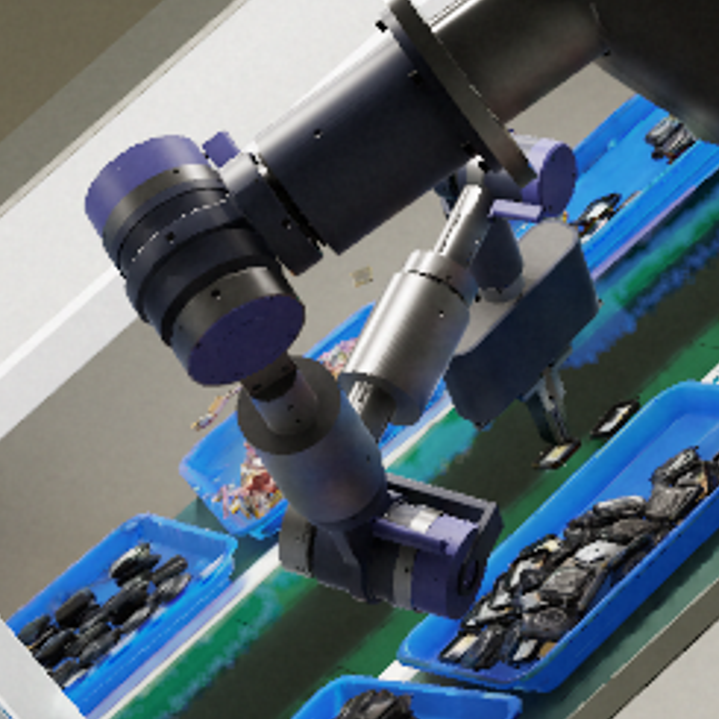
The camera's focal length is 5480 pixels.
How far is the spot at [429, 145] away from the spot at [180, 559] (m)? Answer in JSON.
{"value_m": 1.29}

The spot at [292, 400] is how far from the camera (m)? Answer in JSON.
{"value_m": 3.84}

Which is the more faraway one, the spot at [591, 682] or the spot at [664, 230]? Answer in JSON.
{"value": "spot at [664, 230]"}

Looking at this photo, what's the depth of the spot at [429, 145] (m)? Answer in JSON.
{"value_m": 3.75}

